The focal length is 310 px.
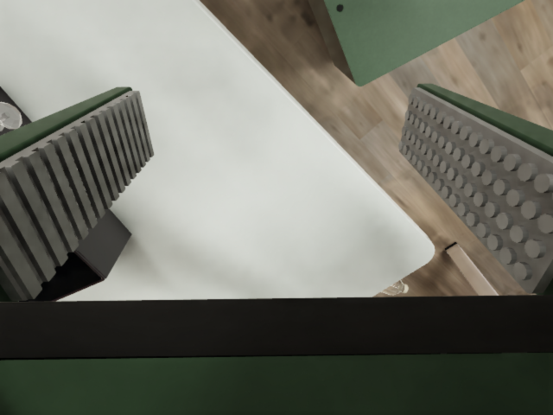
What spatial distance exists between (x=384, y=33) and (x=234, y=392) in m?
0.683

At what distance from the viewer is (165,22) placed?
193 mm

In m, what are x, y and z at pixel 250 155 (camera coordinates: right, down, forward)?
(-0.020, -0.040, 0.241)

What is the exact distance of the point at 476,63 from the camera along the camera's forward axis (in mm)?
905

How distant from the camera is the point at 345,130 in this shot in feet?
3.311

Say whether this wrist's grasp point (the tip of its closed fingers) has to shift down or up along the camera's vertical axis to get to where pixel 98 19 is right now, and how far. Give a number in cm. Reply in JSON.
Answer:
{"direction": "up", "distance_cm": 8.0}

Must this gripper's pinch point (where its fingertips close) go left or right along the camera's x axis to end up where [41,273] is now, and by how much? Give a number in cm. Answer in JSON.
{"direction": "left", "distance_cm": 4.3}

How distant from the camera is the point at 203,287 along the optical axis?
318 millimetres

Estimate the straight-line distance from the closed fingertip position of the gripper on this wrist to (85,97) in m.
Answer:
0.171

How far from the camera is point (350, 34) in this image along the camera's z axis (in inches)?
22.76

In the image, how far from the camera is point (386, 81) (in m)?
0.929

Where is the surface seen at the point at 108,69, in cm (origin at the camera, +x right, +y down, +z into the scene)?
(-11.2, -9.2, 20.7)

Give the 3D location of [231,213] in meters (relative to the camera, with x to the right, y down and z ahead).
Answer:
(-0.039, 0.006, 0.270)

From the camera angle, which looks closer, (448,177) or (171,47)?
(448,177)

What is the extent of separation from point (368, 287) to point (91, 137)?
0.299m

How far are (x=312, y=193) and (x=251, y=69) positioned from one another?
10.6cm

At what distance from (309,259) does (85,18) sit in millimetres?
248

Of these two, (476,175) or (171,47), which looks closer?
(476,175)

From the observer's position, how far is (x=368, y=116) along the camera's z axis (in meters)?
0.984

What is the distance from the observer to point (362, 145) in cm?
103.7

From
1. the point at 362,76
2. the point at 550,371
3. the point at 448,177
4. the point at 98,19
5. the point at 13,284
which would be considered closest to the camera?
the point at 550,371

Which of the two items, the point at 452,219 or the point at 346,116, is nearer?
the point at 346,116

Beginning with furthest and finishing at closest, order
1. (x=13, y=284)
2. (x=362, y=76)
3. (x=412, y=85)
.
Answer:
(x=412, y=85), (x=362, y=76), (x=13, y=284)

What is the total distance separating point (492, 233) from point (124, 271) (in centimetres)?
31.3

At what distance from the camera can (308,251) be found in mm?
293

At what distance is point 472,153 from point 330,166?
0.178m

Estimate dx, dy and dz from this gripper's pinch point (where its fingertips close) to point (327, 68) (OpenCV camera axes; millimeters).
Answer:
(148, -369, 792)
